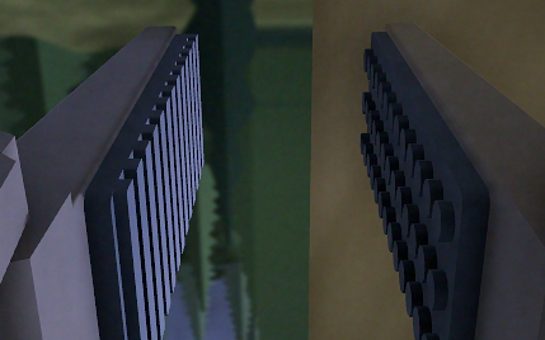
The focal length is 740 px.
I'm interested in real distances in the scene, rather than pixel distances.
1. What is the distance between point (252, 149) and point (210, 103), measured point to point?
1 centimetre
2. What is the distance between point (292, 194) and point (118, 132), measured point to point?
6 centimetres
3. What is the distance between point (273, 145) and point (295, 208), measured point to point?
1 centimetre
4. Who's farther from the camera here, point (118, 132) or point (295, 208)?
point (295, 208)
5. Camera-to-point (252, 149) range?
11 centimetres
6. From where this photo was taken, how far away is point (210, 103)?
11 centimetres
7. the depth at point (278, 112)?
11 centimetres
